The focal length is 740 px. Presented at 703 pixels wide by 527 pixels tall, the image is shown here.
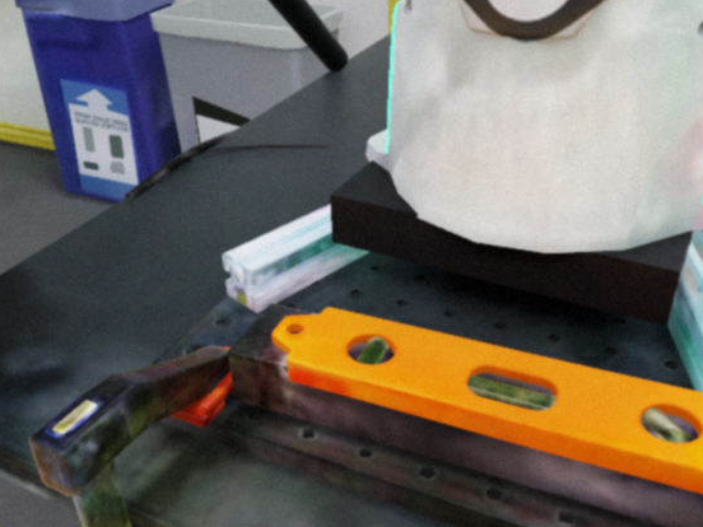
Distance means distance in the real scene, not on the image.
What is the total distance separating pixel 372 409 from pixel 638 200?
136 mm

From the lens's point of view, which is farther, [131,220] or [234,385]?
[131,220]

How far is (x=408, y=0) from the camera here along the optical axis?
0.336 m

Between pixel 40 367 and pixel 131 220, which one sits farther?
pixel 131 220

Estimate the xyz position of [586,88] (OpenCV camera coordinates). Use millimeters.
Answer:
(88, -66, 279)

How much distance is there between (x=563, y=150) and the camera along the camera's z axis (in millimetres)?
290

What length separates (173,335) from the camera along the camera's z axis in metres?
0.376

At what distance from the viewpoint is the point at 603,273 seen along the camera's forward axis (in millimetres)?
305

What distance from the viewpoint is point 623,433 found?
9.76 inches

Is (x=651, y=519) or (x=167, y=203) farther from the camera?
(x=167, y=203)

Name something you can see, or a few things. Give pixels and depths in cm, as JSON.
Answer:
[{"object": "orange spirit level", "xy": [638, 423], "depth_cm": 25.2}]

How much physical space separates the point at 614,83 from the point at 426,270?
0.154m

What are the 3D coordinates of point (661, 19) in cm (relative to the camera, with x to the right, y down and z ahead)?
(11.4, -9.0, 27.3)

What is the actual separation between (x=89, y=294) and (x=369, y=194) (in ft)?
0.572

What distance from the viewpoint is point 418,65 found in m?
0.324

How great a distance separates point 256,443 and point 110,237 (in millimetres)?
224

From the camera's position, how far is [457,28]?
29.2 centimetres

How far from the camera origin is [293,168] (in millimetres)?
554
